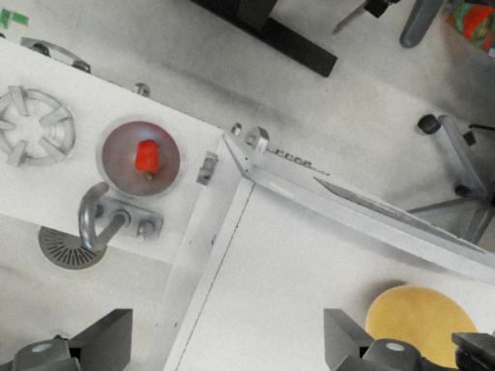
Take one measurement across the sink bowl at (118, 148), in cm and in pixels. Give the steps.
True size ≈ 16.5 cm
Edge pixels: (95, 157), (186, 157)
Apparent size = 186 - 95 = 91 px
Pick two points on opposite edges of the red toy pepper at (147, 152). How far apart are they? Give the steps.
True size ≈ 7.6 cm
Edge pixels: (147, 139), (147, 176)
Apparent size = 176 - 139 = 37 px
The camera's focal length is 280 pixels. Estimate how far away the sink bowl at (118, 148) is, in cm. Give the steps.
Distance = focal length * true size / apparent size = 280 * 16.5 / 91 = 50.8 cm
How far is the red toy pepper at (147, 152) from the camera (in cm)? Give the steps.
Distance = focal length * true size / apparent size = 280 * 7.6 / 37 = 57.5 cm
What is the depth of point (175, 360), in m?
0.20
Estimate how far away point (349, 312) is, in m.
0.21
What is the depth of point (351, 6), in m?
0.93
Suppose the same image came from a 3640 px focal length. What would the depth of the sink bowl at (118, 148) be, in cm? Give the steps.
Distance = focal length * true size / apparent size = 3640 * 16.5 / 91 = 660.0 cm
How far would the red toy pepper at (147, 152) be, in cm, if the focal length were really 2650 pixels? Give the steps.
Distance = focal length * true size / apparent size = 2650 * 7.6 / 37 = 544.3 cm
